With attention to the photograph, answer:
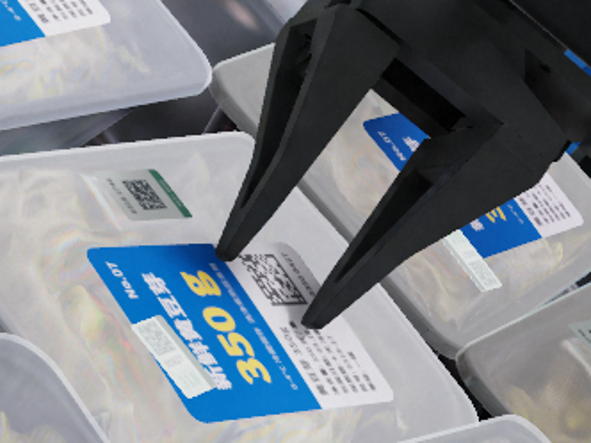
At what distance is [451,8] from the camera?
0.759 metres

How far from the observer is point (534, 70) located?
2.552ft

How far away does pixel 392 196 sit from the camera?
31.65 inches

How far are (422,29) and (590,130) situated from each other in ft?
0.215

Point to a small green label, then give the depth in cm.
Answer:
(458,248), 88.0 cm

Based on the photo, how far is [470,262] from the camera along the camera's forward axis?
2.883 ft

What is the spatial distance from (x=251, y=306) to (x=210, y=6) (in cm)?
26.5

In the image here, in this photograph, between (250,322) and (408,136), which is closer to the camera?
(250,322)

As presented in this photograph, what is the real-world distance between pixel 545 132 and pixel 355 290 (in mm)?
70

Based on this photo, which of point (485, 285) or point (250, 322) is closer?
point (250, 322)

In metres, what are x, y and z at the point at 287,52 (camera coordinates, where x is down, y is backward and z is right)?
(-0.050, -0.798, -0.002)

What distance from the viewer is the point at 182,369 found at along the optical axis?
72.4 cm

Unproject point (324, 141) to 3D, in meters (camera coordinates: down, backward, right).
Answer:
(-0.022, -0.759, 0.008)

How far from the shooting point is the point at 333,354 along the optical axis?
30.93 inches

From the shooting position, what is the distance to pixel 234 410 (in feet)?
2.391

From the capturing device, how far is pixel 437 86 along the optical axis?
772mm

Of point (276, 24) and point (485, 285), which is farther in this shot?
point (276, 24)

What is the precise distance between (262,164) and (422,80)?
0.057 metres
